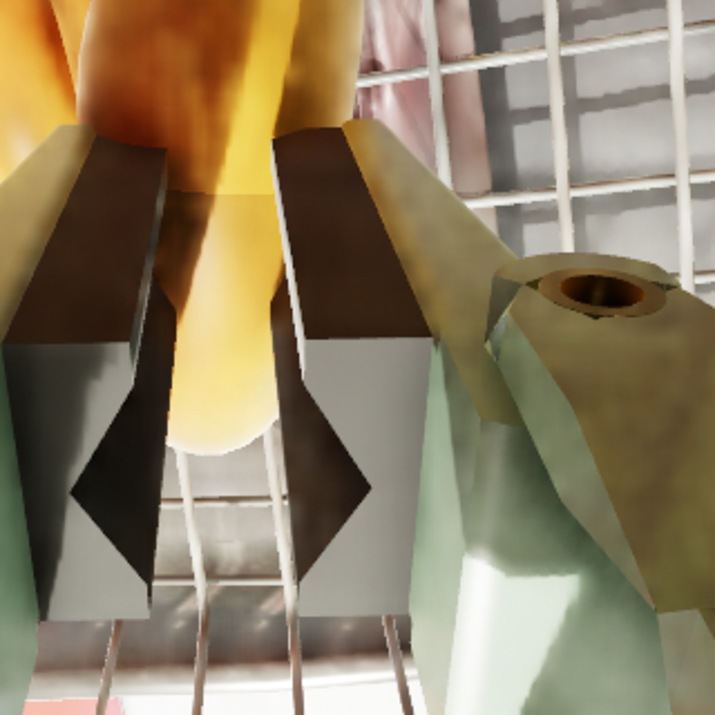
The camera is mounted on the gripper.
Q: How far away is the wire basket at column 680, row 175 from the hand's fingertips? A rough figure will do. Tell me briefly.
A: Around 18 cm to the wire basket at column 680, row 175.
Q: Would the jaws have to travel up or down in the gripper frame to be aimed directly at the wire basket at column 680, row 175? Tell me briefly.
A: It's down.
